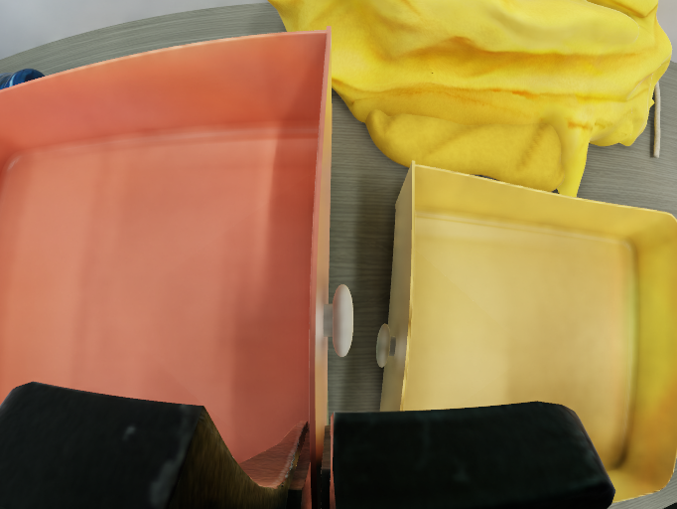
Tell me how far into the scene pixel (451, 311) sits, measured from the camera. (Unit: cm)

24.5

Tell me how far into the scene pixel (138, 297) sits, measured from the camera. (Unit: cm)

16.1

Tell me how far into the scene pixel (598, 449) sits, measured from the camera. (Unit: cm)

22.1

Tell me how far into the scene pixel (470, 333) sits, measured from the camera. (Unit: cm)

24.2

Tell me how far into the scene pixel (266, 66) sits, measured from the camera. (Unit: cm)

13.4

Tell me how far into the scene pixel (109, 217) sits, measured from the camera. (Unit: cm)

17.0

